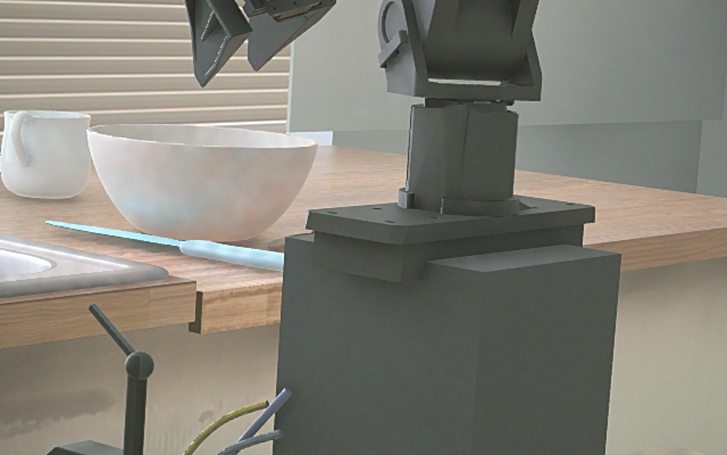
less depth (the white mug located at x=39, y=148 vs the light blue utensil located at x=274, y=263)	the light blue utensil
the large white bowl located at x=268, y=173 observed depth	1.52 meters
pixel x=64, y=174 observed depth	1.76 meters
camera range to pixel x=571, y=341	1.07 meters
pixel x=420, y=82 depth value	1.04 meters
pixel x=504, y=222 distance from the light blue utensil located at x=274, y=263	0.38 meters
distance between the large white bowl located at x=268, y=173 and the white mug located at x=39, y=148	0.32 meters
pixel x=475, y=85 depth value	1.06 meters
